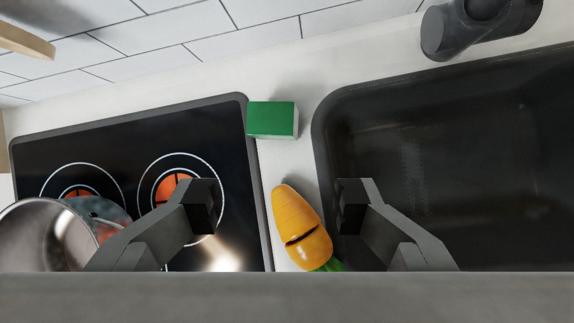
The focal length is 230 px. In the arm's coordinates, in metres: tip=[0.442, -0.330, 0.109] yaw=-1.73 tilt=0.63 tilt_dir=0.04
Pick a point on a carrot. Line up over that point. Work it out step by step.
Carrot: pixel (291, 224)
Going straight down, the gripper lands at: (299, 174)
Error right in the image ≈ -0.002 m
Error up in the image ≈ -0.037 m
Image right, in the arm's axes = (cos(yaw), sin(yaw)) = (cos(-1.73), sin(-1.73)) = (-0.159, -0.987)
Image up, in the arm's axes = (-sin(yaw), cos(yaw)) = (0.987, -0.159)
Move = error right * image right + error up * image up = -0.002 * (-0.159, -0.987) + (-0.037) * (0.987, -0.159) = (-0.036, 0.008) m
New position = tip + move = (0.442, -0.330) + (-0.036, 0.008) = (0.406, -0.322) m
Length of the move = sqrt((-0.036)^2 + 0.008^2) = 0.037 m
Already lined up (within 0.02 m)? 0.037 >= 0.02, so no
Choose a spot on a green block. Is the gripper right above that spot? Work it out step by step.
Green block: pixel (273, 120)
Going straight down, the gripper lands at: (299, 174)
Error right in the image ≈ -0.016 m
Error up in the image ≈ 0.042 m
Image right, in the arm's axes = (cos(yaw), sin(yaw)) = (cos(-1.73), sin(-1.73)) = (-0.159, -0.987)
Image up, in the arm's axes = (-sin(yaw), cos(yaw)) = (0.987, -0.159)
Move = error right * image right + error up * image up = -0.016 * (-0.159, -0.987) + 0.042 * (0.987, -0.159) = (0.044, 0.009) m
New position = tip + move = (0.442, -0.330) + (0.044, 0.009) = (0.486, -0.321) m
Length of the move = sqrt(0.044^2 + 0.009^2) = 0.045 m
Lined up (within 0.02 m)? 0.045 >= 0.02, so no
